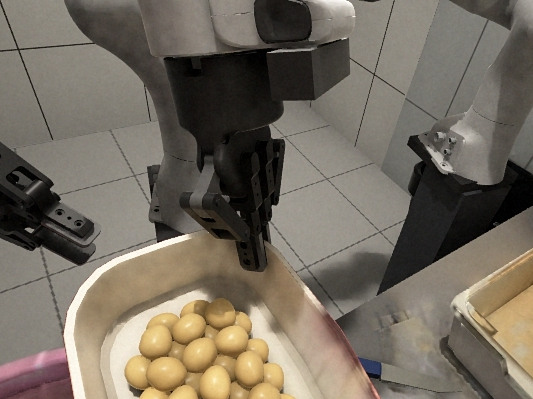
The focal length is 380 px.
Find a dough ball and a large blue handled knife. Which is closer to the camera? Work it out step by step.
Dough ball: pixel (171, 368), depth ≈ 25.6 cm
Large blue handled knife: pixel (395, 375), depth ≈ 49.0 cm
Depths: 25.6 < 49.0
Answer: dough ball
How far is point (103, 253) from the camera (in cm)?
145.3
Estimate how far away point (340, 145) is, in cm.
224.1
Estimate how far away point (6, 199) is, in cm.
28.8
